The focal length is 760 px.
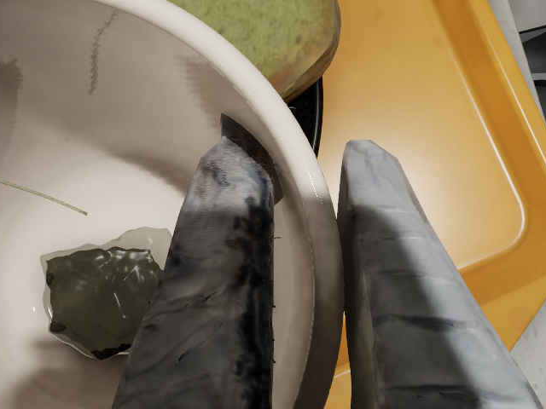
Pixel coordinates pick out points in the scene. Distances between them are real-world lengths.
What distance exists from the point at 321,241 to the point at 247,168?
2.1 centimetres

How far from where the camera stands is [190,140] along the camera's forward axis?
16.2 centimetres

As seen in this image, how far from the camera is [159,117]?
0.156 meters

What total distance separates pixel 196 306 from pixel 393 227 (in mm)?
28

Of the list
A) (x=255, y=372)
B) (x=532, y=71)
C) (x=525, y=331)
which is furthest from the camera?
(x=532, y=71)

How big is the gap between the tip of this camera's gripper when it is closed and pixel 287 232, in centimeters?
1.9

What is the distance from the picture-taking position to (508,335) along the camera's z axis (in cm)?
25.6

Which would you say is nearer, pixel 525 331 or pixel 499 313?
pixel 499 313

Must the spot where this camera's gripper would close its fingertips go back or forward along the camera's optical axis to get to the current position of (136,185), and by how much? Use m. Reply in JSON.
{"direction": "forward", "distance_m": 0.062}

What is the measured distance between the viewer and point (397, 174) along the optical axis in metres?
0.108

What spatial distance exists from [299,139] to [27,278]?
111 millimetres

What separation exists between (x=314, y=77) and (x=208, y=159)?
15.0cm

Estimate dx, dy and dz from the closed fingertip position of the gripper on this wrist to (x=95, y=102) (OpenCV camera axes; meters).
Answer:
(-0.038, -0.014, 0.029)

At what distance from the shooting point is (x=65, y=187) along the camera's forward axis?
183mm

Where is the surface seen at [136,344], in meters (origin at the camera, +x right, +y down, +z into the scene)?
(-0.014, 0.015, 0.079)

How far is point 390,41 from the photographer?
287mm

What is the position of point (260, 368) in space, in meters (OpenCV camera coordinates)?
(-0.001, 0.017, 0.076)

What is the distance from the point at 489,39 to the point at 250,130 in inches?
7.23

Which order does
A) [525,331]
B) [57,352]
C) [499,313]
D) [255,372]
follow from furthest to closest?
1. [525,331]
2. [499,313]
3. [57,352]
4. [255,372]

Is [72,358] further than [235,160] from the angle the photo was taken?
Yes

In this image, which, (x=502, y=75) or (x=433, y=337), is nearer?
(x=433, y=337)

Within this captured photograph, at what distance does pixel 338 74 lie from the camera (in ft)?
0.937

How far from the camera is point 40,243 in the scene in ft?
0.607

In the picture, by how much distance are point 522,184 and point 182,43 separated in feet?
0.678

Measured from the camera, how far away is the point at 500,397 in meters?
0.073

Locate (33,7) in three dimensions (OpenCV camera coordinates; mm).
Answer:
(-34, -28, 106)

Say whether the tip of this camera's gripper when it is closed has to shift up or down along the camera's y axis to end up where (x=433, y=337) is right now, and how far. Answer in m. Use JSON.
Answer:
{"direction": "down", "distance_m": 0.021}
